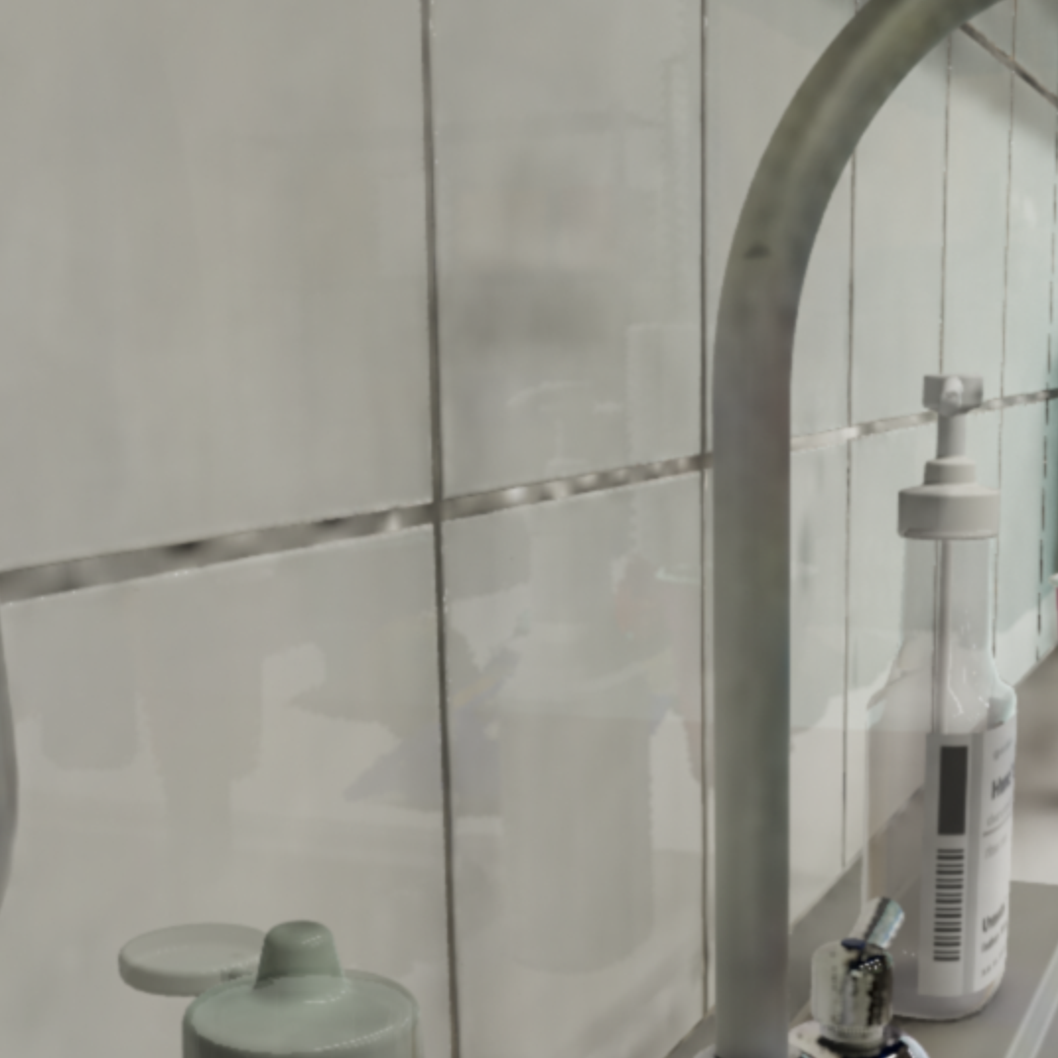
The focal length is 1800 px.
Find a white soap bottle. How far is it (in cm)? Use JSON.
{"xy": [926, 771], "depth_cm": 61.7}
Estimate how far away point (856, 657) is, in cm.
82.6
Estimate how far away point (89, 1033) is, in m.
0.323
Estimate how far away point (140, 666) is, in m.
0.329
